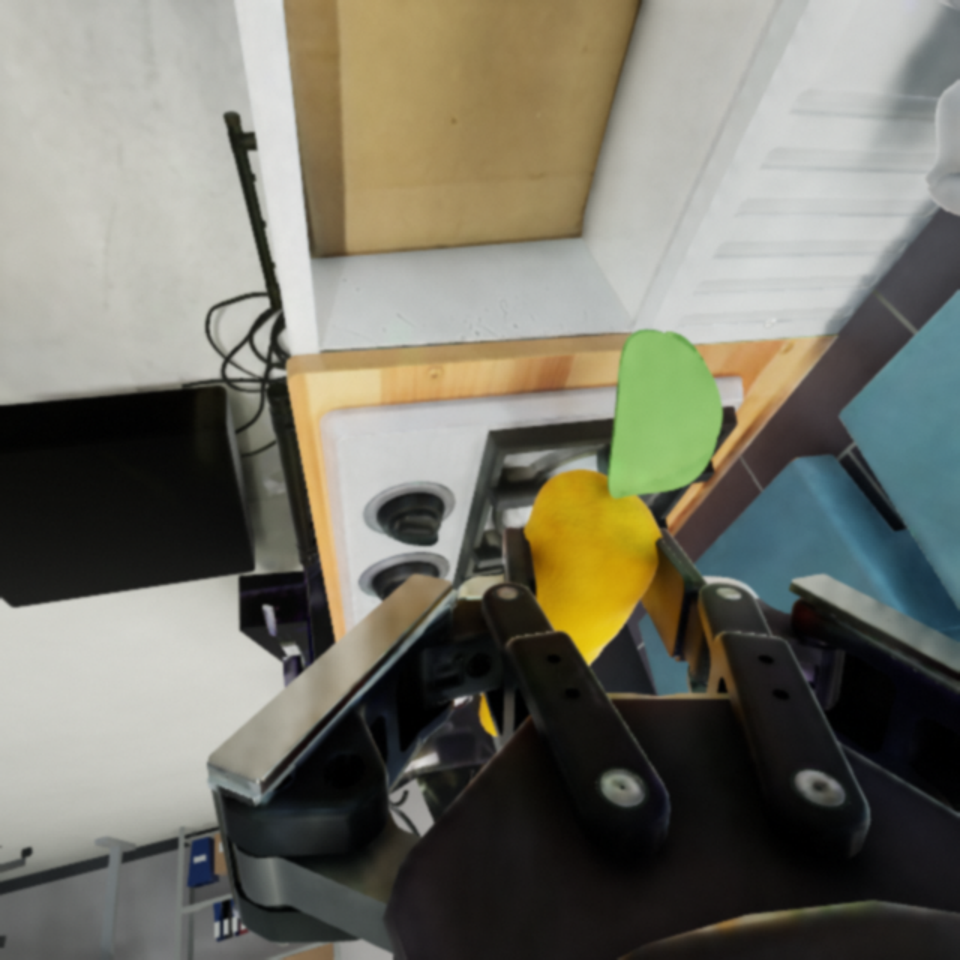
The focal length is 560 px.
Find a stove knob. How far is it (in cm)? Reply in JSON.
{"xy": [416, 518], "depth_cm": 28.9}
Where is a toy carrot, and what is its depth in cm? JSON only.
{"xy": [668, 435], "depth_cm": 14.4}
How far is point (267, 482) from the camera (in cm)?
117.5
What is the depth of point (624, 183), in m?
0.270
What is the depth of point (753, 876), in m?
0.067
